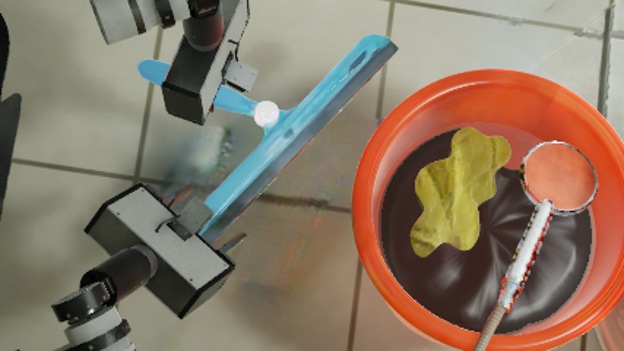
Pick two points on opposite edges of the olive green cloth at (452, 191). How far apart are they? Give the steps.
Real size ≈ 16.3 cm
Edge pixels: (427, 255), (477, 131)
Size in the image = √((477 − 427)² + (255 − 131)²) = 134 px
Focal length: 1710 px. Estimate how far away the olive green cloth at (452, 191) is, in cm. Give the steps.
Distance = focal length × real size ÷ size in the image = 1710 × 16.3 ÷ 134 = 208.0 cm
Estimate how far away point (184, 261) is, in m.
1.807
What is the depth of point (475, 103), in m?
2.016
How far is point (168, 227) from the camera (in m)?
1.836
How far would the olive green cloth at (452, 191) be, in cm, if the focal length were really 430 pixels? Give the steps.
Distance = focal length × real size ÷ size in the image = 430 × 16.3 ÷ 134 = 52.3 cm
